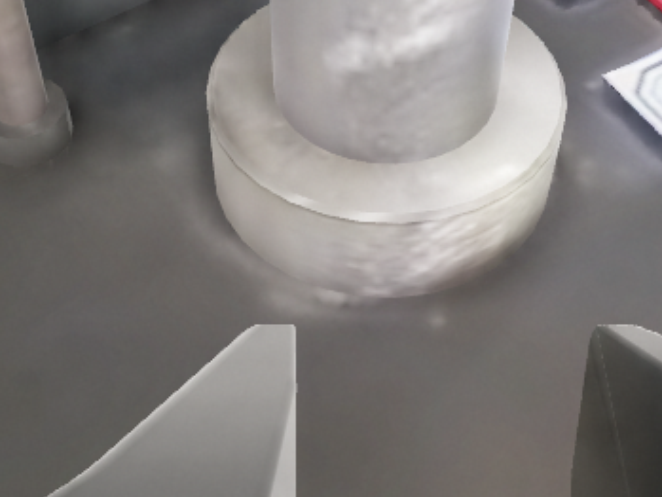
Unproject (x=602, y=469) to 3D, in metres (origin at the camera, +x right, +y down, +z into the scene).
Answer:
(0.017, 0.014, 0.072)

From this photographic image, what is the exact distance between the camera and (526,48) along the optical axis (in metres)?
0.19

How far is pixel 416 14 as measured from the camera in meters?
0.15

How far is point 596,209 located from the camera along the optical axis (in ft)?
0.63

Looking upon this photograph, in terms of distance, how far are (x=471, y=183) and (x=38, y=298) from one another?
2.78 inches

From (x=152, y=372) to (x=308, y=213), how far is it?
0.111ft

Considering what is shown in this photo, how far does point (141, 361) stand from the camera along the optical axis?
0.567 ft

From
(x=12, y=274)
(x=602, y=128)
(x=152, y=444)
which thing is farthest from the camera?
(x=602, y=128)

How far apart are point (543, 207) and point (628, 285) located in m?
0.02

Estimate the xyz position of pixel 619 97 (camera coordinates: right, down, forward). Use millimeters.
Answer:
(53, -28, 211)

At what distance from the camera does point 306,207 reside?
0.17 meters

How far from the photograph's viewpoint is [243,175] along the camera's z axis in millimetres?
174

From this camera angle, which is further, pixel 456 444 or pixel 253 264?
pixel 253 264

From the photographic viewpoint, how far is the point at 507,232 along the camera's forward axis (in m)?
0.18

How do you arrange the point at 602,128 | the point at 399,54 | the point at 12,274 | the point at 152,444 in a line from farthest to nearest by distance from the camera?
the point at 602,128
the point at 12,274
the point at 399,54
the point at 152,444

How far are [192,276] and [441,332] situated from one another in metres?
0.04

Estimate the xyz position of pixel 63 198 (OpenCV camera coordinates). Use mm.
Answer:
(-46, -9, 194)

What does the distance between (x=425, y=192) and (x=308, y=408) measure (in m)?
0.04

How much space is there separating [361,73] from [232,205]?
3.7 cm

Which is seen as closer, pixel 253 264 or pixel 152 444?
pixel 152 444

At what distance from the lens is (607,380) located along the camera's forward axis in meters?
0.07

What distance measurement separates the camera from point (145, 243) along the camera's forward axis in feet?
0.62
